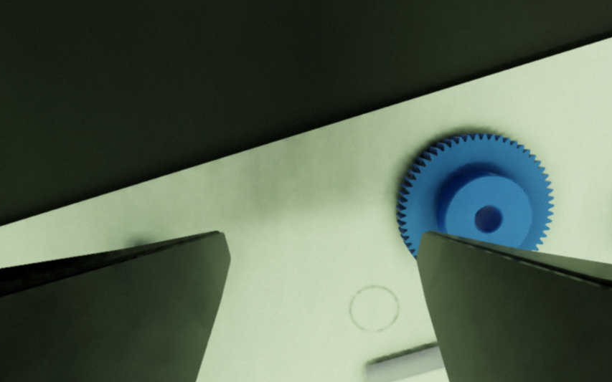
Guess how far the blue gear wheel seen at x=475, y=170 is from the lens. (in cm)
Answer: 14.3 cm
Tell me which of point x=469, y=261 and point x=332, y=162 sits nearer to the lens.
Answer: Point x=469, y=261
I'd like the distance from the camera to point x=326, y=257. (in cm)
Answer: 16.1 cm
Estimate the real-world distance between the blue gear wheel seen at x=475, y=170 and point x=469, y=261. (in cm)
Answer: 8.7 cm
